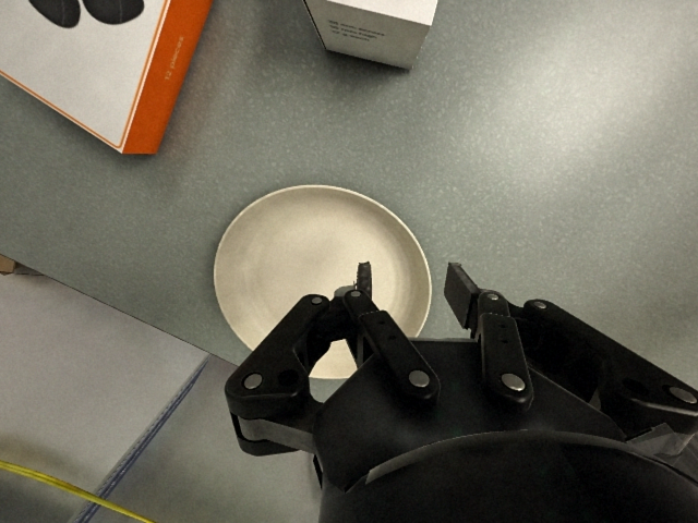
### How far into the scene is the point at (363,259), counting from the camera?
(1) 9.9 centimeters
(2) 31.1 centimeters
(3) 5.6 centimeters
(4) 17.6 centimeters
2

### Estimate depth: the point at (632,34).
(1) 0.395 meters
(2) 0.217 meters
2

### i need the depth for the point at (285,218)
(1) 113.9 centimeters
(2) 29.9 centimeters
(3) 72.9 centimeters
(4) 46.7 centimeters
2

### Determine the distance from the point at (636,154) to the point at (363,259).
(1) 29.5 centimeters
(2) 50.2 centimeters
1

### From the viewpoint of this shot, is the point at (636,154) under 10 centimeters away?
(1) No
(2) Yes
1

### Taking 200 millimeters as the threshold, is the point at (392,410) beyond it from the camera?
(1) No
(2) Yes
1

